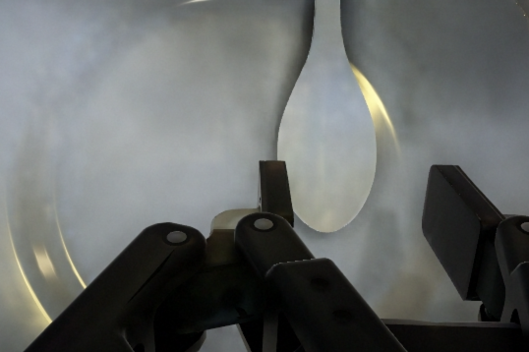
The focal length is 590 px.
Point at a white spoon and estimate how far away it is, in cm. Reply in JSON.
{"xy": [336, 178], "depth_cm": 20.0}
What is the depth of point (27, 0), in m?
0.195
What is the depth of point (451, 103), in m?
0.196
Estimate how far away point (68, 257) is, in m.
0.199
